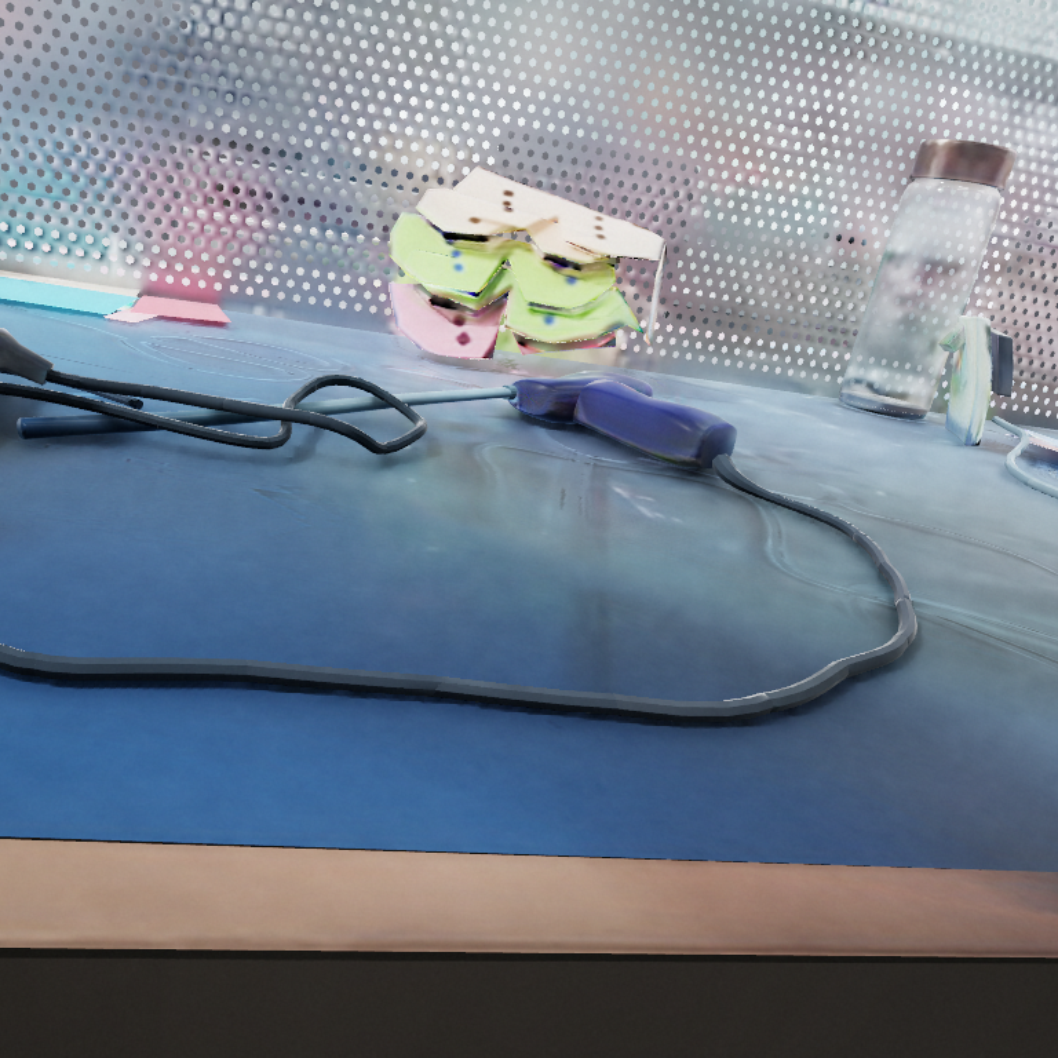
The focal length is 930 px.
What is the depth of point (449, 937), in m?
0.12
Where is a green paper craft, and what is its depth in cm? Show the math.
Location: (616, 313)
Edges: (423, 284), (640, 325)
Size in pixels = √((640 - 423)² + (325 - 284)²) = 221 px
Physical size ≈ 13.7 cm
Distance = focal length · physical size / size in pixels = 930 · 13.7 / 221 = 57.7 cm
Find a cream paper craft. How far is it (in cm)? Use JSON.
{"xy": [616, 234], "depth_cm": 58.0}
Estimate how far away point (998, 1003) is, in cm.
13.7
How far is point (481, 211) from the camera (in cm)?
58.5
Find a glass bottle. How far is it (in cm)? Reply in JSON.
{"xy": [886, 374], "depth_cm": 68.4}
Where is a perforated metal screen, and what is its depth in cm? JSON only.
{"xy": [642, 361], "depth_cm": 71.6}
